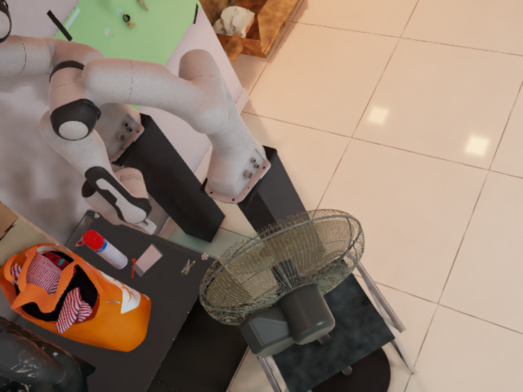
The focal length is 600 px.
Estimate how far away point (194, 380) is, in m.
2.032
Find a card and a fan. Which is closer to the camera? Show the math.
Card: pixel (151, 251), depth ≈ 200.6 cm
Fan: pixel (313, 242), depth ≈ 161.7 cm
Compare the depths: 161.7 < 200.6
Closer: fan
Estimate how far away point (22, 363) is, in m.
1.569
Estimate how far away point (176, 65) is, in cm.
244.4
